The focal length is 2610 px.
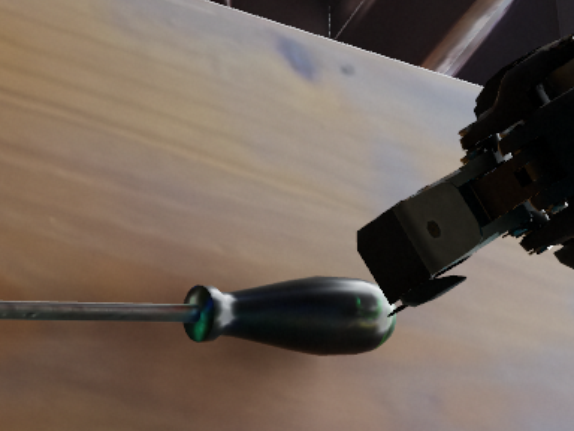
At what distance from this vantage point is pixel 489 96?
73.7 cm

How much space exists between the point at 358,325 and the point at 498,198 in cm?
21.3

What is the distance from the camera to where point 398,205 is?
0.682m

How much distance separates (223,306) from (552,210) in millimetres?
215

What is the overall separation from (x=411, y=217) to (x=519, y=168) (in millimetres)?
48

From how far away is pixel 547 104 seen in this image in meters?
0.636

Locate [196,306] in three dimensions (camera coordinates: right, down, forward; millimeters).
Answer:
(-29, 29, 833)

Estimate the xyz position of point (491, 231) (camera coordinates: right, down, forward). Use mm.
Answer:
(52, 4, 659)

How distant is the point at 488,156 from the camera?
659 millimetres

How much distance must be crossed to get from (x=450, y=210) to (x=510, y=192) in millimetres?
25

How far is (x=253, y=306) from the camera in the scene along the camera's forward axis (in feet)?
2.754

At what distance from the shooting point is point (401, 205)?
2.233ft

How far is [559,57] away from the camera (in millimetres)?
653

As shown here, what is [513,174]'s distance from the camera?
641mm

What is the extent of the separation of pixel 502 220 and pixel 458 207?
0.041ft

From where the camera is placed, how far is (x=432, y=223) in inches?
26.50

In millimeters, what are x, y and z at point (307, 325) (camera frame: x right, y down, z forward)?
(7, 36, 848)
